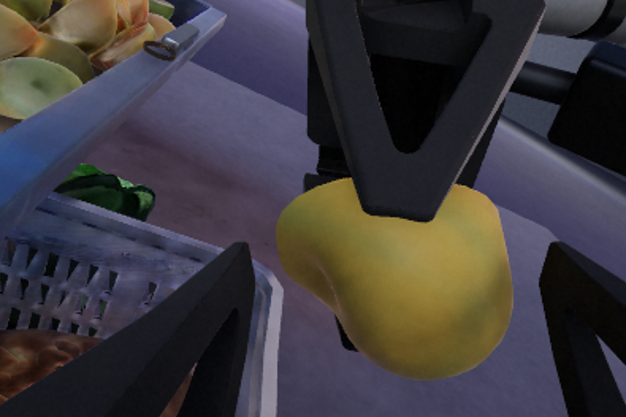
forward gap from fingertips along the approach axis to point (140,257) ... 24.0 centimeters
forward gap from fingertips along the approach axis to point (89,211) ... 24.9 centimeters
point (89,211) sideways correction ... Left by 25.6 centimeters
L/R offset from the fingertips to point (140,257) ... Left by 22.2 centimeters
